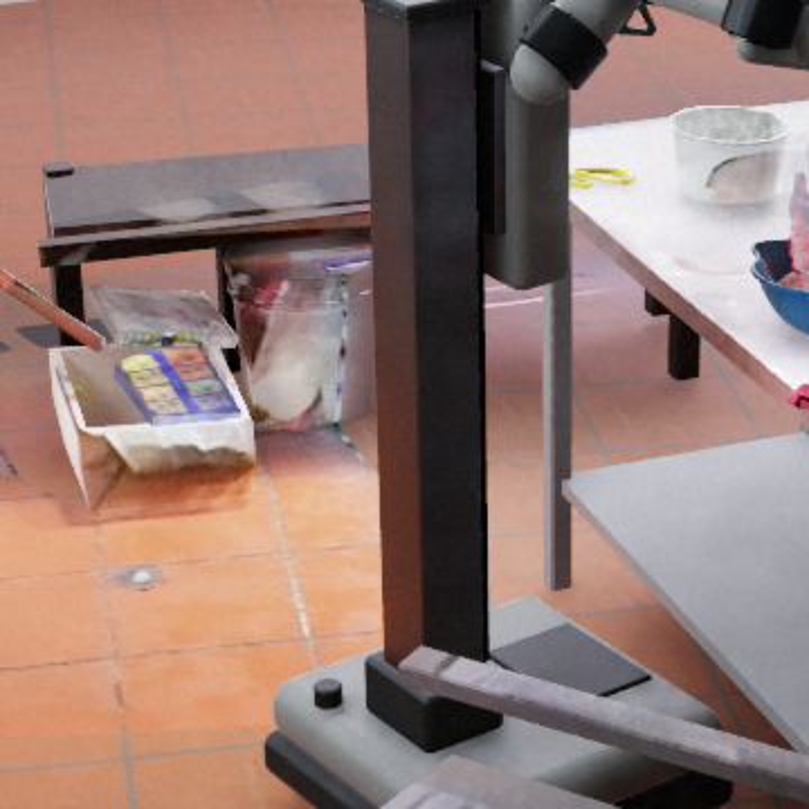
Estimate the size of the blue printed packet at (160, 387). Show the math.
Real size: about 16.9 cm
Edge pixels: (126, 391), (222, 380)
Size in pixels = sqrt((222 - 126)^2 + (391 - 380)^2) = 97 px
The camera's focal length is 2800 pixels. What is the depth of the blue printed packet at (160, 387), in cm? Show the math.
Distance from the camera = focal length * real size / size in pixels = 2800 * 16.9 / 97 = 487.8 cm
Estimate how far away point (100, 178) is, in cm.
516.2
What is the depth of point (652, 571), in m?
4.244
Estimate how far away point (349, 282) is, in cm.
505.0
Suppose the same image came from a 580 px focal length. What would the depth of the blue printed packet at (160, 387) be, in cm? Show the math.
Distance from the camera = focal length * real size / size in pixels = 580 * 16.9 / 97 = 101.1 cm
